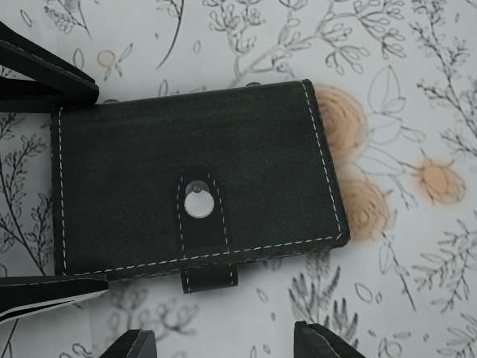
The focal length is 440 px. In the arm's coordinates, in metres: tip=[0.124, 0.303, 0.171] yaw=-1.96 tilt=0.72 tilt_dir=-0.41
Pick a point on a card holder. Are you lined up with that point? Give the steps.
Card holder: pixel (215, 156)
Where the gripper would land if lowered vertically: (218, 337)
Offset right in the picture ≈ 0.001 m
Offset up in the picture ≈ 0.065 m
Picture right, in the arm's axes = (cos(yaw), sin(yaw)) = (cos(-1.96), sin(-1.96)) = (-0.379, -0.925)
Picture up, in the arm's axes = (-sin(yaw), cos(yaw)) = (0.925, -0.379)
Move = offset right × picture right + offset up × picture up = 0.001 × (-0.379, -0.925) + 0.065 × (0.925, -0.379) = (0.060, -0.026) m
Goal = tip + move = (0.124, 0.303) + (0.060, -0.026) = (0.184, 0.277) m
Length of the move = √(0.060² + (-0.026)²) = 0.065 m
Lined up (within 0.02 m)? 0.065 ≥ 0.02, so no
